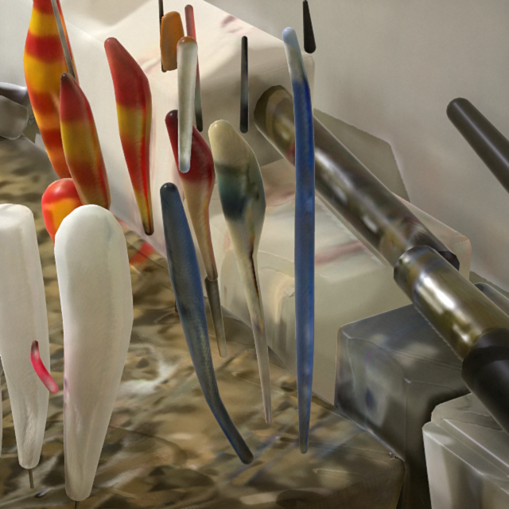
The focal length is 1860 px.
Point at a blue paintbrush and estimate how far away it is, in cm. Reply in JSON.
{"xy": [177, 266], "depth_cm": 51.8}
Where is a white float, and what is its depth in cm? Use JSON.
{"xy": [87, 401], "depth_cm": 49.7}
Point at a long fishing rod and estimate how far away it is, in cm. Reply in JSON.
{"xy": [489, 141], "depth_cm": 60.4}
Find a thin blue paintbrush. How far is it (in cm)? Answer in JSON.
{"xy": [308, 159], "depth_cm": 50.9}
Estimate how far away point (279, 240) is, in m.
0.646
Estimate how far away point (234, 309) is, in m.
0.652
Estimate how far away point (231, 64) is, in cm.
69.0
